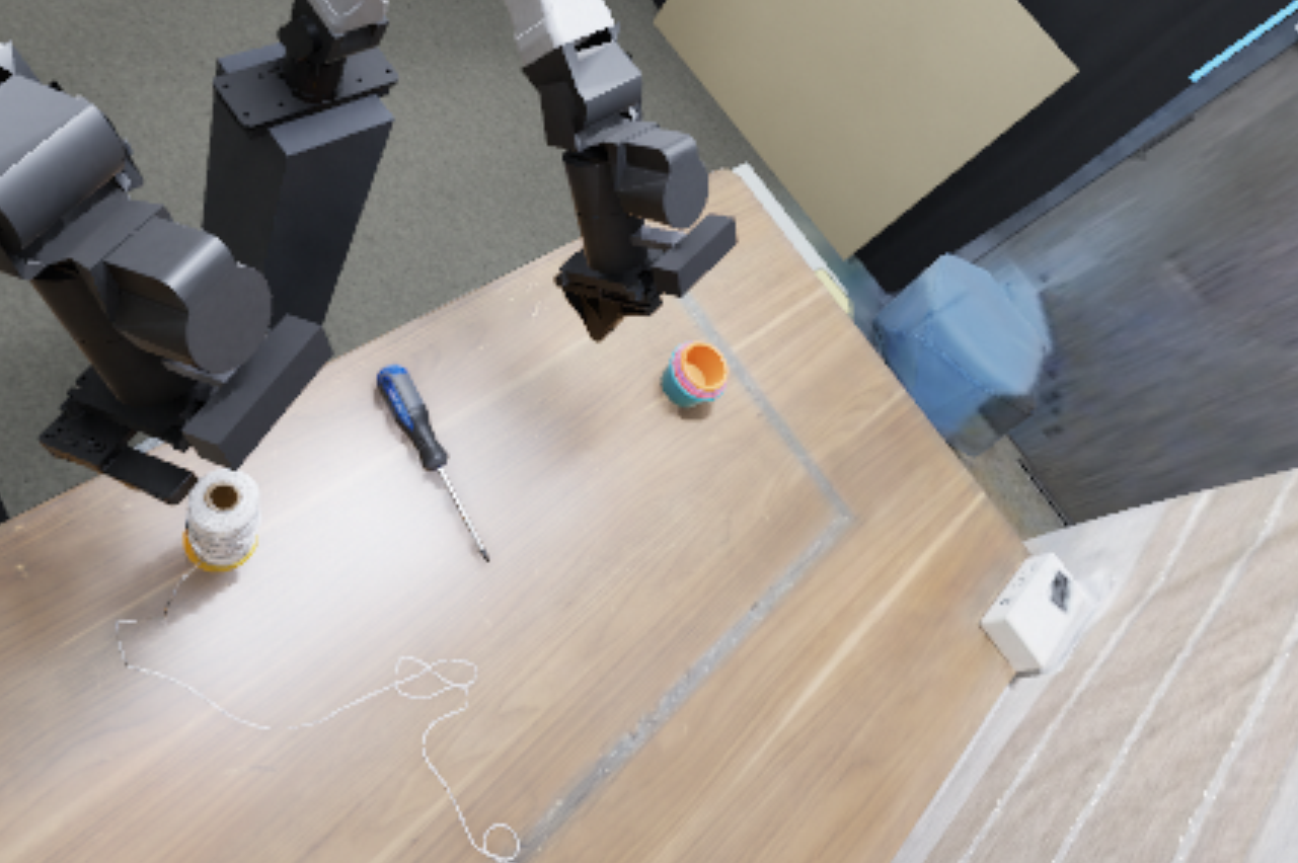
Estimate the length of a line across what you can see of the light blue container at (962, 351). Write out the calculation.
Real size ~ 42.7 cm
Edges: (912, 285), (1019, 425)
Size in pixels = sqrt((1019 - 912)**2 + (425 - 285)**2) = 176 px
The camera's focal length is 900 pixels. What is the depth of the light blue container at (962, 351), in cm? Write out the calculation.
Distance from the camera = focal length * real size / size in pixels = 900 * 42.7 / 176 = 218.4 cm
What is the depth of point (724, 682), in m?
0.922
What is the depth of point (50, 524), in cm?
73.2
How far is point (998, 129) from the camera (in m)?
2.127
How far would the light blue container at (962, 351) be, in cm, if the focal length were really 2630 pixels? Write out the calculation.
Distance from the camera = focal length * real size / size in pixels = 2630 * 42.7 / 176 = 638.1 cm
